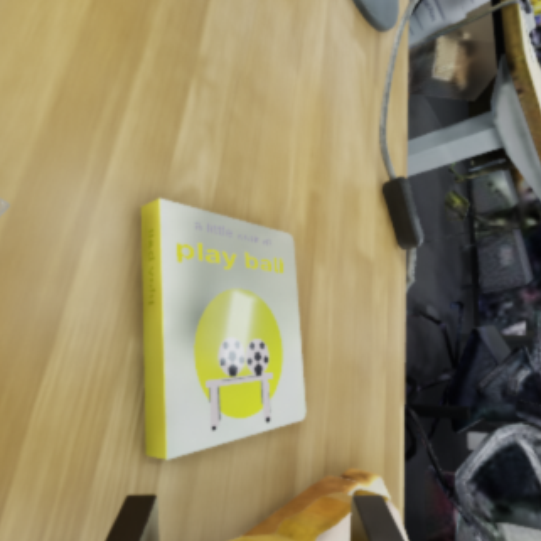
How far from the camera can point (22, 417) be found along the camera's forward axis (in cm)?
12.4

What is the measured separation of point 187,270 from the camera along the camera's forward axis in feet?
0.556

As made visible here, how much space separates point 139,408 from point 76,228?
0.072 meters

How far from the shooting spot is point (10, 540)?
115mm

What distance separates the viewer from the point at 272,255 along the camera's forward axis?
0.215 meters

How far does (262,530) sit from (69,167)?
6.91 inches

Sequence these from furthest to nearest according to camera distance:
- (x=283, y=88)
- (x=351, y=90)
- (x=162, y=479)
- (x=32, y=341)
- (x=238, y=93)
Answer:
(x=351, y=90) → (x=283, y=88) → (x=238, y=93) → (x=162, y=479) → (x=32, y=341)

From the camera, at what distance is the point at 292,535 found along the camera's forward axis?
16.7 centimetres

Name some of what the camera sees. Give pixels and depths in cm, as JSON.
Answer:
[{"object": "black inline switch", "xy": [407, 228], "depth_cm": 37.0}, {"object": "book", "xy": [233, 361], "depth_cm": 18.1}, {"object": "desk lamp cable", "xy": [386, 93], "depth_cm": 37.5}]

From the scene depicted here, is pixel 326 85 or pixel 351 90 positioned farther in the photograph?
pixel 351 90

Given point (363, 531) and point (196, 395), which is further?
point (196, 395)

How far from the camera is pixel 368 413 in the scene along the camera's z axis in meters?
0.293

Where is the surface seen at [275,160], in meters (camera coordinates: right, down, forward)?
(0.002, -0.065, 0.254)

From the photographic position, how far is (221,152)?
0.713ft

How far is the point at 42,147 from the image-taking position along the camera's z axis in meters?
0.144

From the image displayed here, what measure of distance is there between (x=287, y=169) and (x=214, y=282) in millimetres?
112

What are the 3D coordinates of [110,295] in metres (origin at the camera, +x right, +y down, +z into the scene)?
(-0.061, 0.010, 0.154)

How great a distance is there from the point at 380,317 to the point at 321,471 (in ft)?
0.441
